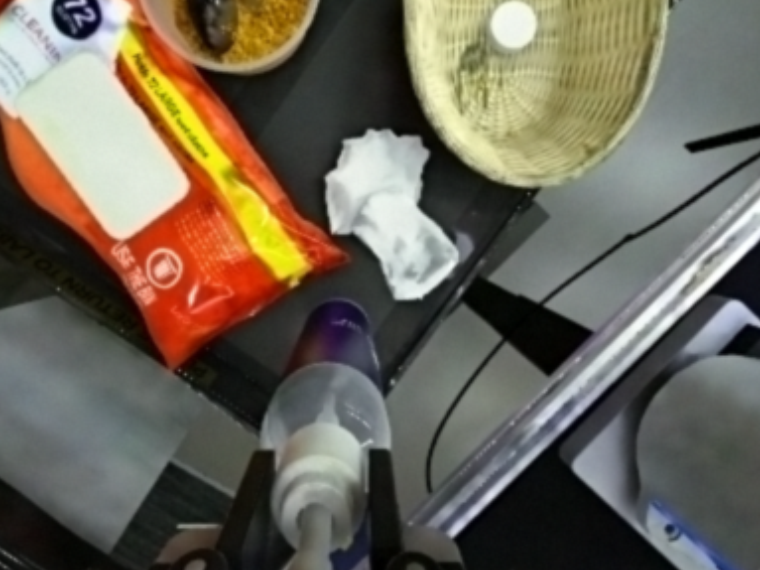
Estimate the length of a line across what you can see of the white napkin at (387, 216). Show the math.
Actual size ~ 12.6 cm
Edge pixels: (364, 137), (411, 299)
Size in pixels = sqrt((411 - 364)**2 + (299 - 137)**2) = 169 px
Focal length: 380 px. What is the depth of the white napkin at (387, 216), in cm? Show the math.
Depth = focal length * actual size / size in pixels = 380 * 12.6 / 169 = 28.3 cm
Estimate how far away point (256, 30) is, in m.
0.272
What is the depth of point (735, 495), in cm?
23.9
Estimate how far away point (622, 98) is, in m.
0.249
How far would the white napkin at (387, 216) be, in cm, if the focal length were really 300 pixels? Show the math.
Depth = focal length * actual size / size in pixels = 300 * 12.6 / 169 = 22.4 cm
